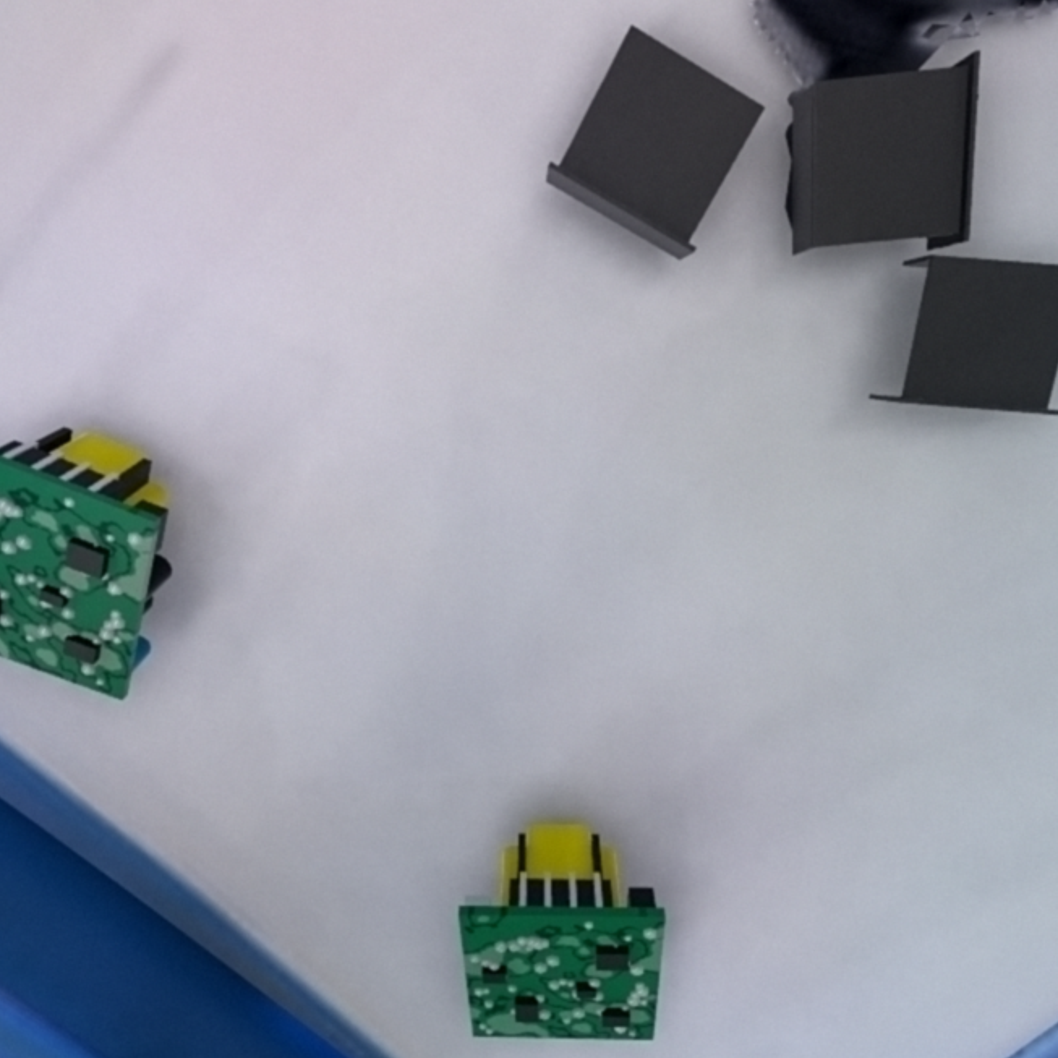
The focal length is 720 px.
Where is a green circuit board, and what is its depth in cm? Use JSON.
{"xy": [46, 579], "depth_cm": 10.5}
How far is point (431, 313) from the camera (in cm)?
11.5
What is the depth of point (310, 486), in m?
0.122
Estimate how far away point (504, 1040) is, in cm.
14.4
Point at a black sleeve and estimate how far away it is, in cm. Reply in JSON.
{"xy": [985, 315], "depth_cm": 10.2}
